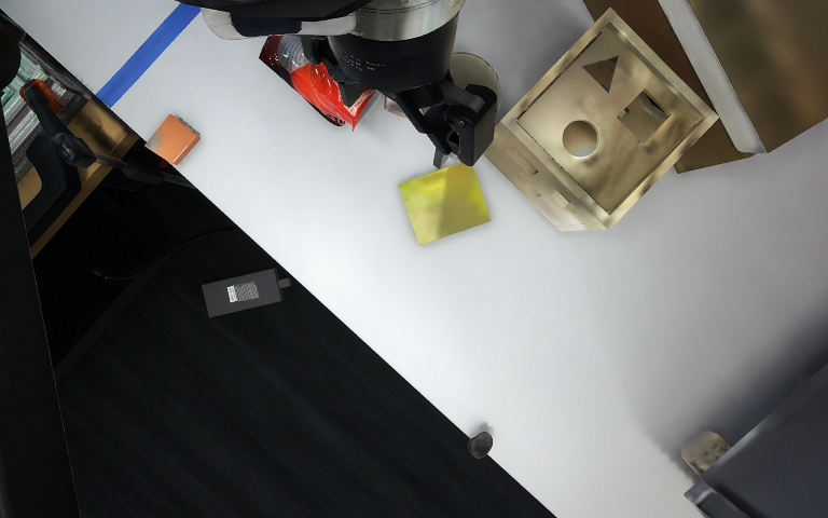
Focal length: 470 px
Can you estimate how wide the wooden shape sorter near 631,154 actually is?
11.9 cm
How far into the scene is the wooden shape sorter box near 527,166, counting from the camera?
48.7 cm
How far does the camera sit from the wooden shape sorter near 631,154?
43.3 cm
